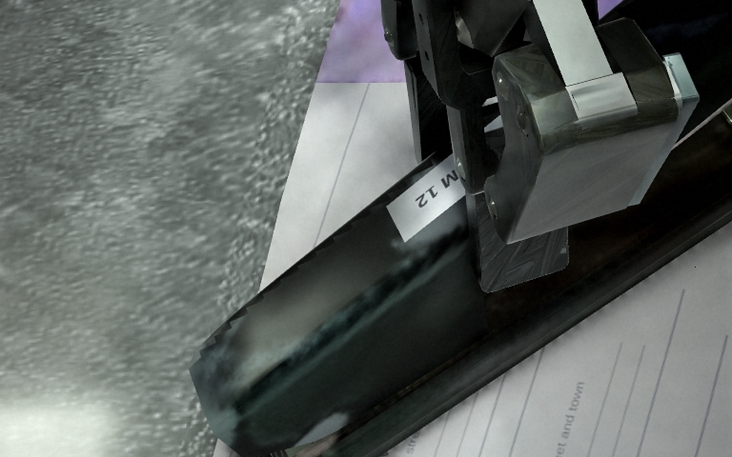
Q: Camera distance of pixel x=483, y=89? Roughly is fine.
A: 15 in
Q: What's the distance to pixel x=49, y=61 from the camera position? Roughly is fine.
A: 24 in
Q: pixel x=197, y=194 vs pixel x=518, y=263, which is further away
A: Pixel x=197, y=194
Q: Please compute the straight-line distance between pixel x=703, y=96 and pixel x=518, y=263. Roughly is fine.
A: 2 in
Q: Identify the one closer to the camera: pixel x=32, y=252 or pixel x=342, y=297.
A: Pixel x=342, y=297
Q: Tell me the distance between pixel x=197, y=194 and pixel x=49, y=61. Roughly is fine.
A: 4 in
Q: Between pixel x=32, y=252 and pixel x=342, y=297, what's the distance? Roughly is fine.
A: 6 in
